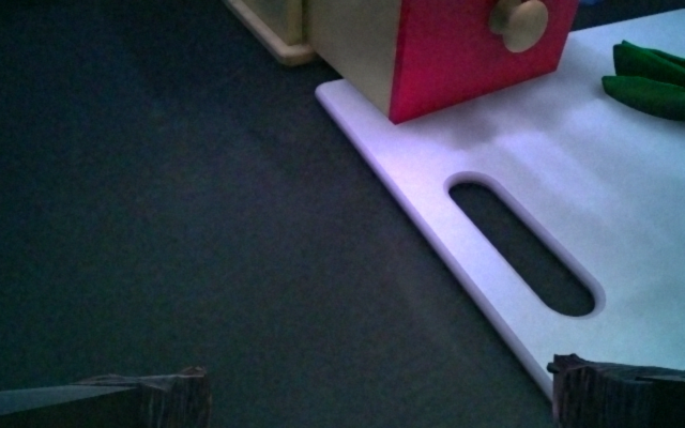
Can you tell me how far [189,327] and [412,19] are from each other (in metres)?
0.155

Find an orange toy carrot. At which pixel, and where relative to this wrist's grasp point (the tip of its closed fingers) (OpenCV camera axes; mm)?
[636, 74], offset (145, -104, 191)

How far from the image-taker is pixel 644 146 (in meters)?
0.281

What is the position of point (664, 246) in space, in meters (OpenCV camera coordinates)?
(0.127, 0.013, 0.231)

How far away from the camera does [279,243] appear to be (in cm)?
23.4

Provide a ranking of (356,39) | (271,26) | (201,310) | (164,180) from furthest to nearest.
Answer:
(271,26), (356,39), (164,180), (201,310)

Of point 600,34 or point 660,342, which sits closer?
point 660,342

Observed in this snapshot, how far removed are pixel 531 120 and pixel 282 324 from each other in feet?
0.557

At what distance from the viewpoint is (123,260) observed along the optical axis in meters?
0.224

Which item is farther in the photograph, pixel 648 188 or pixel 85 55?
pixel 85 55

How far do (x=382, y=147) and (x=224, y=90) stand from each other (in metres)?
0.101

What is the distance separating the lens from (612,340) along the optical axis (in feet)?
0.646

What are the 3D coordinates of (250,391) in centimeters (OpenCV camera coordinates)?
(-2.9, 5.7, 18.6)

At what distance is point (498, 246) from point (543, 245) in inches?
0.74

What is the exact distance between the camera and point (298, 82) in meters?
0.325

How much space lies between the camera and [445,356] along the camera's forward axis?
19.8 centimetres

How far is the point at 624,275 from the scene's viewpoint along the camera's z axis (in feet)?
0.718

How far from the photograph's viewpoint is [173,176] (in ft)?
0.860
